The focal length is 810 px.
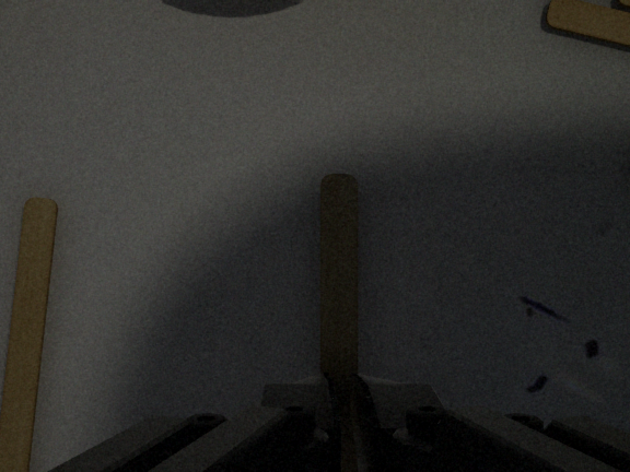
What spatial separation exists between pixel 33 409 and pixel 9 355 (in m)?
0.015

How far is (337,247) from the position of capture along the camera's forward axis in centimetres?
18.4

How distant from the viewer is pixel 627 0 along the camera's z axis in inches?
8.58

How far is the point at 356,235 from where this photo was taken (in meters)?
0.184

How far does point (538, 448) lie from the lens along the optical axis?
0.094 meters

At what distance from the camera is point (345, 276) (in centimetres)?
18.4

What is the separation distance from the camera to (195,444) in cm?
9.4

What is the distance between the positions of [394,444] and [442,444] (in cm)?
1.1

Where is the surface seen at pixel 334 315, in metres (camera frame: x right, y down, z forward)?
(0.004, 0.018, 0.183)

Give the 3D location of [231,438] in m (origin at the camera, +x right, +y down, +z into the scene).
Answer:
(-0.010, 0.024, 0.096)

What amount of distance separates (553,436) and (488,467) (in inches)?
0.41

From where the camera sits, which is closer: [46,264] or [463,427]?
[463,427]

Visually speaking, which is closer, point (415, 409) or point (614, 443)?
point (614, 443)

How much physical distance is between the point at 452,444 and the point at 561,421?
14 mm

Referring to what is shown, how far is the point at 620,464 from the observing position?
93mm

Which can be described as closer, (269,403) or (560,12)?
(269,403)

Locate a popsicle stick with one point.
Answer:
(590, 26)

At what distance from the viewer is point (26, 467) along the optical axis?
0.211 meters
